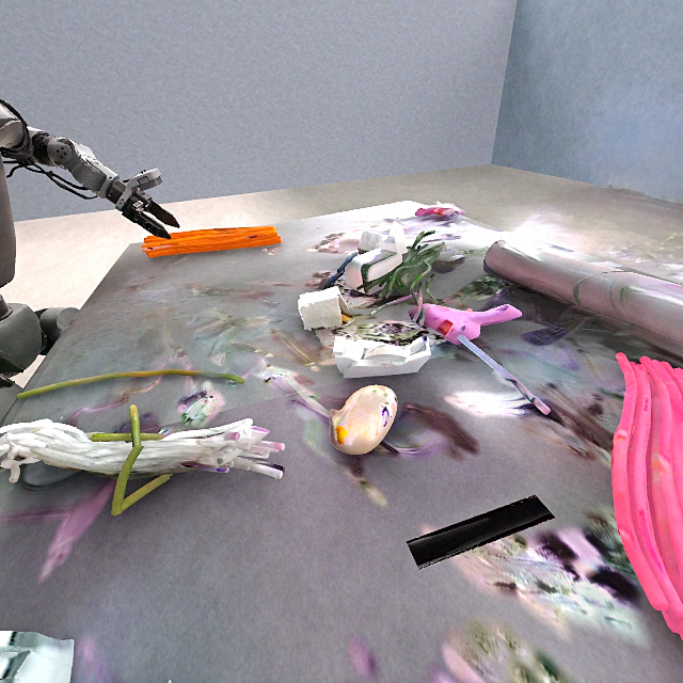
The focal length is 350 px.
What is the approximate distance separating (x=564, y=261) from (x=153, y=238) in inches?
32.04

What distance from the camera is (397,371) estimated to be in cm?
40.5

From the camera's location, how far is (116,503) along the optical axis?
26.8 centimetres

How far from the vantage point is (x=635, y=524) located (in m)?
0.219

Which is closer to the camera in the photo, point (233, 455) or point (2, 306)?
point (233, 455)

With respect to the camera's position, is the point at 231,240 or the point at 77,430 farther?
the point at 231,240

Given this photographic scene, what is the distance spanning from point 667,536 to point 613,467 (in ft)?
0.147

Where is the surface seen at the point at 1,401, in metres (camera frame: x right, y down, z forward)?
(-0.559, 0.099, 0.575)

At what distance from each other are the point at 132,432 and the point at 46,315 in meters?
0.641

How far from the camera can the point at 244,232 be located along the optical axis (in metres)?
0.819

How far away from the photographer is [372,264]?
557 mm

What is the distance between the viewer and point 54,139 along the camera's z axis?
702mm

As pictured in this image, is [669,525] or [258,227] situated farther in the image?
[258,227]

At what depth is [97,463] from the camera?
0.294m

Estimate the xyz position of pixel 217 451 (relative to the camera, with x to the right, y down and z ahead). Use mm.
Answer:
(-104, 93, 294)

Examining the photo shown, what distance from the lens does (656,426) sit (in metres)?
0.285

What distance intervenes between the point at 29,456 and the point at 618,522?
462 millimetres

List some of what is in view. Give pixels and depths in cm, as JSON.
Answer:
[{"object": "long cylinder roll", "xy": [537, 272], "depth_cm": 52.2}, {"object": "white block", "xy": [311, 305], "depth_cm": 49.0}, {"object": "white plastic holder", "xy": [368, 355], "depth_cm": 39.5}, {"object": "thin yellow-green stem", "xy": [46, 387], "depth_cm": 42.2}]
